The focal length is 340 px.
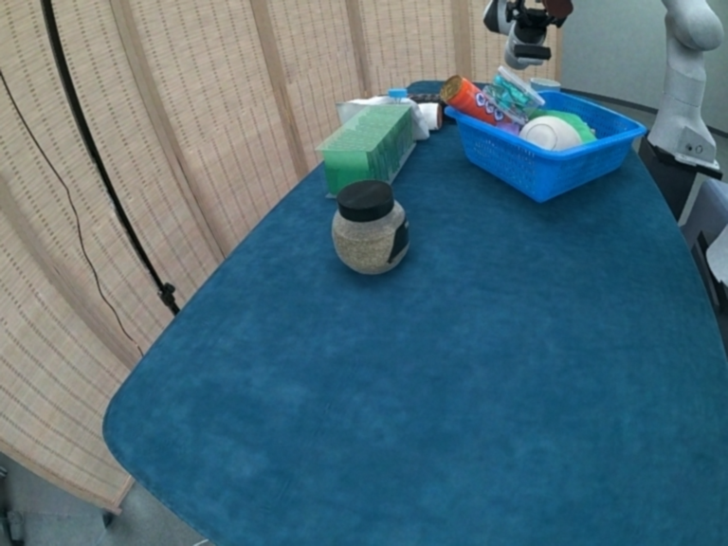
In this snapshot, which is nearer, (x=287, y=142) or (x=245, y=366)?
(x=245, y=366)

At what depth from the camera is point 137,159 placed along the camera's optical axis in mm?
797

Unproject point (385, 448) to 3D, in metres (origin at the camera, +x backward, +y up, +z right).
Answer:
(-0.264, -0.151, 0.018)

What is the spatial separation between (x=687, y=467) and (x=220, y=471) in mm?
444

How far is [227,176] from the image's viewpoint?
1113 millimetres

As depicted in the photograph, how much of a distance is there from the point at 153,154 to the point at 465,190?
884 mm

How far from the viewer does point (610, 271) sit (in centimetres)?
36.1

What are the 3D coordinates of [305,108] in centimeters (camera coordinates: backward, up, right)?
(-130.5, 69.4, -24.6)

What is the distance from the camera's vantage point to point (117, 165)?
74.0cm

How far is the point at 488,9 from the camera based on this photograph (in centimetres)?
69.0

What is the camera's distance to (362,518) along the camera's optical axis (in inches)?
8.74

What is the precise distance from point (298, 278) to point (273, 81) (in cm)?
103.5

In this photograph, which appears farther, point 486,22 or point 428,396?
point 486,22

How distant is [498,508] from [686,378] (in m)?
0.25

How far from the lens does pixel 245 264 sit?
474mm

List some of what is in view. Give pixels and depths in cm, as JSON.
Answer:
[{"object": "spice jar", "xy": [380, 243], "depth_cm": 37.5}, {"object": "white plastic package", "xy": [355, 107], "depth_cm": 68.5}, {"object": "blue basket", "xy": [570, 172], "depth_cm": 44.3}]

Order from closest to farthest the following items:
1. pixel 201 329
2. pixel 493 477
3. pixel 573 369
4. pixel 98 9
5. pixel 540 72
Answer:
pixel 493 477, pixel 573 369, pixel 201 329, pixel 98 9, pixel 540 72

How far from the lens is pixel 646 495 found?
17.4 centimetres
